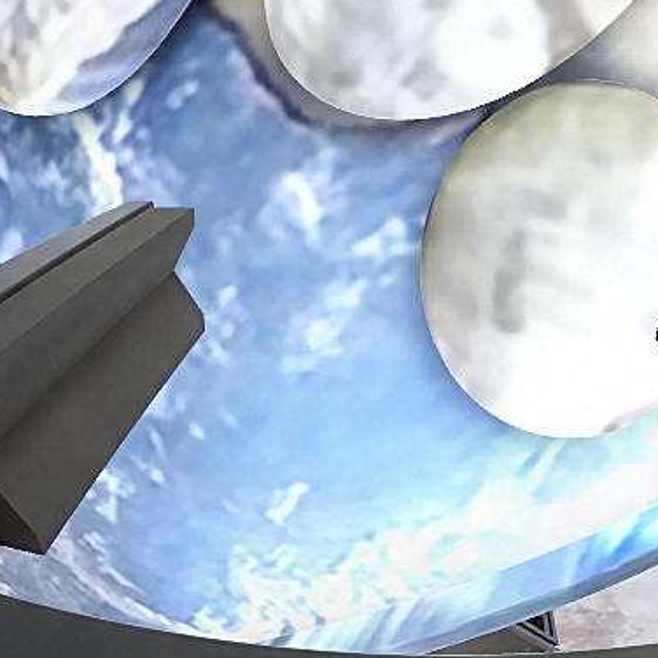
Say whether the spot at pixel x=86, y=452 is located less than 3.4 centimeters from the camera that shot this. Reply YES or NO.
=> NO
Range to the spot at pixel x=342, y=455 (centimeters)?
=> about 19.1 centimeters
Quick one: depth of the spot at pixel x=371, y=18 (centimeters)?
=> about 12.4 centimeters
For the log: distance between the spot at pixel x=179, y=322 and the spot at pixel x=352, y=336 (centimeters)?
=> about 8.1 centimeters
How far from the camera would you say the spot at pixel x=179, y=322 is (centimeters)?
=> about 9.9 centimeters
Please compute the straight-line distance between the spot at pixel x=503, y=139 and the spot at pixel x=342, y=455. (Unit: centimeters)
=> about 10.4 centimeters
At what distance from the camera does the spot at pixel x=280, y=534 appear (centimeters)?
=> about 20.8 centimeters
